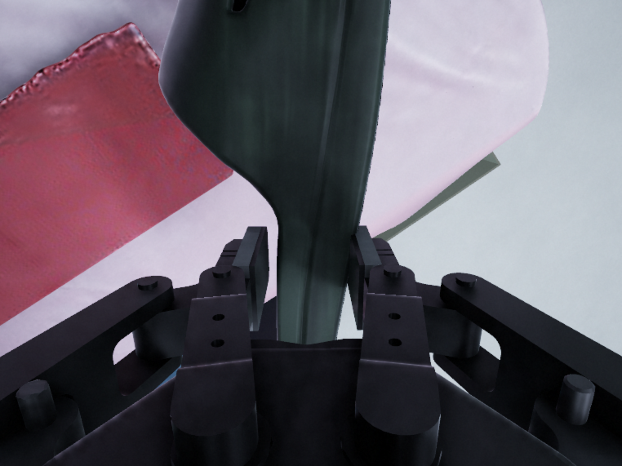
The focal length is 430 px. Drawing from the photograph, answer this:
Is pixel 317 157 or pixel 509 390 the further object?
pixel 317 157

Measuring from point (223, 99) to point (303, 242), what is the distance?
53mm

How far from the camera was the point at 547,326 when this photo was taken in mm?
93

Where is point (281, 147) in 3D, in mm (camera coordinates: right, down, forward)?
(-9, -26, 131)

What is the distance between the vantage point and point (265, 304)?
668 mm

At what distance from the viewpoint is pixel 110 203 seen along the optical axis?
0.972ft

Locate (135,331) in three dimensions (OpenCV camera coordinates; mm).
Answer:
(-45, 25, 111)

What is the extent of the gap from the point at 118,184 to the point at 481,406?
0.917ft

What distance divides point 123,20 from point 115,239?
15.4 cm

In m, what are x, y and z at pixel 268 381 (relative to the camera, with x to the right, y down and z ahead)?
(-0.008, 0.027, 0.079)

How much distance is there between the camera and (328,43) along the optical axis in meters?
0.115

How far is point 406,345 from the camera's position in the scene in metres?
0.078

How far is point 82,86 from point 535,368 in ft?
0.935

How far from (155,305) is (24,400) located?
0.116 feet

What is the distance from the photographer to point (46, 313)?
0.361 m

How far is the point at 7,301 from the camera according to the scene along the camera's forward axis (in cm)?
30.1

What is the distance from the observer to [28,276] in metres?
0.298

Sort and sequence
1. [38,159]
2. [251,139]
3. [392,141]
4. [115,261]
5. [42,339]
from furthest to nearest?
[392,141] → [115,261] → [38,159] → [251,139] → [42,339]

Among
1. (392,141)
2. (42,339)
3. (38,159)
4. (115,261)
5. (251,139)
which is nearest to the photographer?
(42,339)

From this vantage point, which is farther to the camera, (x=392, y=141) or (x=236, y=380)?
(x=392, y=141)

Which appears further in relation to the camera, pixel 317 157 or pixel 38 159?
pixel 38 159

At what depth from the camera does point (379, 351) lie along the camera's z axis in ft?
0.252

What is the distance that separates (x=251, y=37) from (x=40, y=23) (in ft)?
0.838
